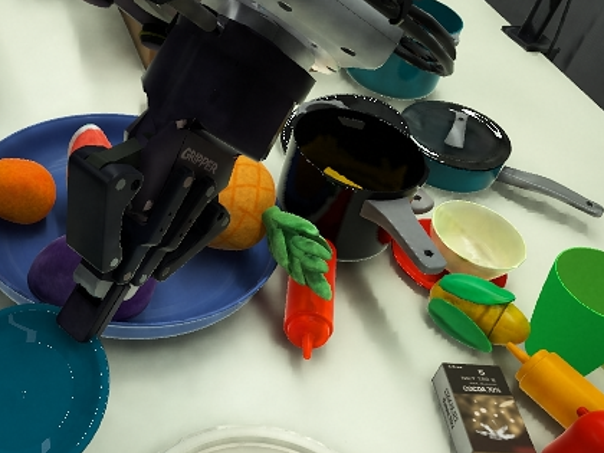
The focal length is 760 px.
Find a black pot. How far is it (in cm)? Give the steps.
Location: (321, 140)
Edge pixels: (356, 260), (378, 116)
Apparent size = √((378 − 356)² + (260 − 116)²) = 146 px
Real size ≈ 13.0 cm
Distance from the camera = focal length × real size ÷ apparent size = 760 × 13.0 ÷ 146 = 67.7 cm
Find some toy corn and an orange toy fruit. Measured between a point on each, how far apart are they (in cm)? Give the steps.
Toy corn: at (460, 298), depth ≈ 58.2 cm
Orange toy fruit: at (25, 194), depth ≈ 57.7 cm
Offset in the image plane ≈ 33.9 cm
Depth offset = 58.2 − 57.7 = 0.5 cm
Total distance = √(offset in the image plane² + depth offset²) = √(33.9² + 0.5²) = 33.9 cm
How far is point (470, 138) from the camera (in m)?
0.763
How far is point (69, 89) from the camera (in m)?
0.767
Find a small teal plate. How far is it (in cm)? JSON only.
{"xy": [13, 381], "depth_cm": 40.3}
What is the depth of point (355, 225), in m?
0.601
